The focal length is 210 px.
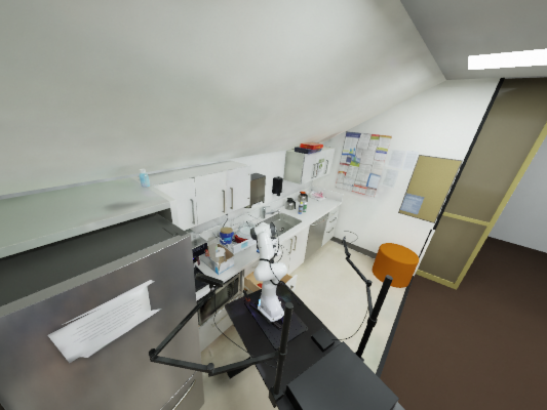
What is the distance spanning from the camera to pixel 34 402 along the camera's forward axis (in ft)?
2.237

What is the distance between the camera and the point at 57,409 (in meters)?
0.752

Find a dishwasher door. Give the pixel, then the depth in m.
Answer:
[314,228], 3.345 m

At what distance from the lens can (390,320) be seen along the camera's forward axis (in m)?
2.765

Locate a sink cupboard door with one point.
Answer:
[299,258]

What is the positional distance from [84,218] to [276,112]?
134.8cm

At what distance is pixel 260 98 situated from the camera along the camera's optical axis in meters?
1.227

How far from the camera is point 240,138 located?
180.6 centimetres

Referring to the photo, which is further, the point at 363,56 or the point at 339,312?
the point at 339,312

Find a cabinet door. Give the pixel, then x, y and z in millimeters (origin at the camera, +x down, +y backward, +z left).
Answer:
(236, 183), at (-219, -2120, 399)

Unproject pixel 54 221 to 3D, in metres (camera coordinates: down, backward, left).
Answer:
(0.081, -0.920, 1.068)

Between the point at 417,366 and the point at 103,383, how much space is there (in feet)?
9.055

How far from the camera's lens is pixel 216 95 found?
1005 millimetres

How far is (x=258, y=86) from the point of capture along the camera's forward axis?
3.558ft

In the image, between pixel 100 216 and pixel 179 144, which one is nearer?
pixel 100 216

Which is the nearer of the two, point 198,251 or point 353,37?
point 353,37

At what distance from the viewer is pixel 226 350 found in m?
2.175

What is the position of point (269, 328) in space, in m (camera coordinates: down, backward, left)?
(0.902, -1.533, 0.045)

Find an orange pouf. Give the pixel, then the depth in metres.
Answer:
[394,263], 3.174 metres

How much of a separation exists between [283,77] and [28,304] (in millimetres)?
1385

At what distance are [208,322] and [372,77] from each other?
2.520m
